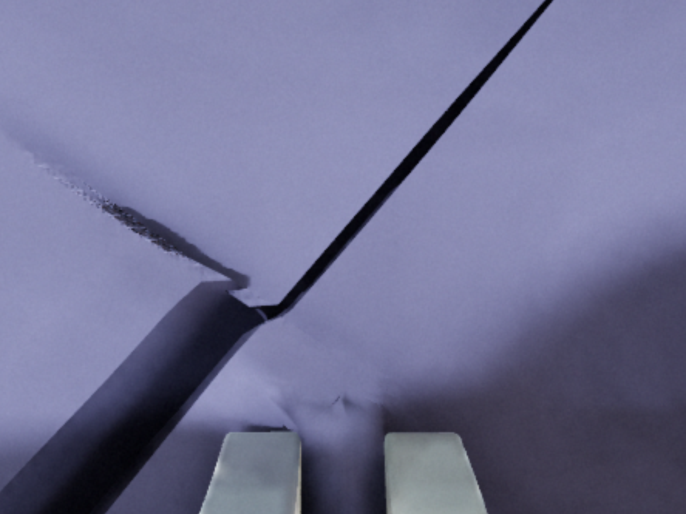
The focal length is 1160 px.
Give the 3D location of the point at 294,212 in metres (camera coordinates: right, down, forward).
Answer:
(-0.005, -0.005, 0.127)

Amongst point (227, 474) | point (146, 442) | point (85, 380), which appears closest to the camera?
point (227, 474)

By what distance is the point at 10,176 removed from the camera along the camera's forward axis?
0.134 metres

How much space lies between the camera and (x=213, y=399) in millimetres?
111

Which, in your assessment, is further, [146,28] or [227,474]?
[146,28]

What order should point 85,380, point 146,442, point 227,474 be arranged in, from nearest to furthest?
point 227,474, point 85,380, point 146,442

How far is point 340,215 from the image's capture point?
0.415 feet

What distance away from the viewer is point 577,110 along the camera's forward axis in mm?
133

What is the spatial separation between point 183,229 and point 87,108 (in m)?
0.023

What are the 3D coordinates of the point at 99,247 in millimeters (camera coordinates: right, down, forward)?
(-25, -1, 118)

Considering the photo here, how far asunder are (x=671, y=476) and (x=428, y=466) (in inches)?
2.13

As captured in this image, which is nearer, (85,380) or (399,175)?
(85,380)

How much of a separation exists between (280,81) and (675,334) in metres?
0.055

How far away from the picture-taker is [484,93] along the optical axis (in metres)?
0.133

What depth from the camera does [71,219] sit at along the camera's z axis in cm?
12.4

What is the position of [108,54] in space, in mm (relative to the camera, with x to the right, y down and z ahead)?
(-29, -25, 144)

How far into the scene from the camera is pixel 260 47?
14.1 cm

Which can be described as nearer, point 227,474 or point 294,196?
point 227,474

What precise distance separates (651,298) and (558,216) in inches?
0.58

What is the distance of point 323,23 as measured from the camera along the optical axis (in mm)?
142

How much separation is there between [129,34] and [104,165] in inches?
0.78

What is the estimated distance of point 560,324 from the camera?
0.129 meters
